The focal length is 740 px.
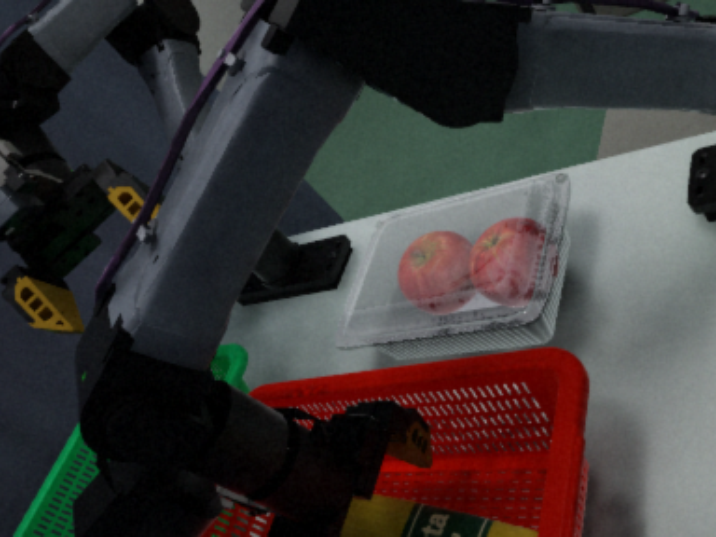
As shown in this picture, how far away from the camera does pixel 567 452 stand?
44.6cm

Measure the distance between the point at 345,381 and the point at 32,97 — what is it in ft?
1.259

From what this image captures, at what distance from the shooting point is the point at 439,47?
1.191 feet

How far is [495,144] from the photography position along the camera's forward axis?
7.329 feet

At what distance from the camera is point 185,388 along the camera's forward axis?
1.326ft

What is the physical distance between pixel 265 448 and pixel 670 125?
3.126ft

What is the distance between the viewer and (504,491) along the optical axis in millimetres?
577

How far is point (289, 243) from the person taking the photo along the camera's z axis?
0.946 meters

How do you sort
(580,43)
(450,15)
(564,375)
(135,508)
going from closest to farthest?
1. (450,15)
2. (580,43)
3. (135,508)
4. (564,375)

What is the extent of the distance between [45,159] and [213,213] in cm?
36.5

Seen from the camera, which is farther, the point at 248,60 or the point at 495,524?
the point at 495,524

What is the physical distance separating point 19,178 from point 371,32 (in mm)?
353

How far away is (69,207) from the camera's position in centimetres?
64.0

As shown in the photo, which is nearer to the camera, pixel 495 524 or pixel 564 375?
pixel 564 375

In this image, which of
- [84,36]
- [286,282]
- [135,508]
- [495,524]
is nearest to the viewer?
[135,508]

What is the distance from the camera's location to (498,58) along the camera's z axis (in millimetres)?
377

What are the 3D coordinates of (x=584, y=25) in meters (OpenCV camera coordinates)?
(0.128, -0.138, 0.413)

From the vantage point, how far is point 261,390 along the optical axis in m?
0.687

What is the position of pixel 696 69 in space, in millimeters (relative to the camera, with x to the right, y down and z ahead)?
(211, -124, 451)

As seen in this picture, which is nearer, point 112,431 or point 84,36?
point 112,431

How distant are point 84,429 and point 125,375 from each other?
0.037 m

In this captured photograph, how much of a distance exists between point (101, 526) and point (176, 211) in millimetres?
197

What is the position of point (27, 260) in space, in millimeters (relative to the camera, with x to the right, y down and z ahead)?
(-291, -7, 665)
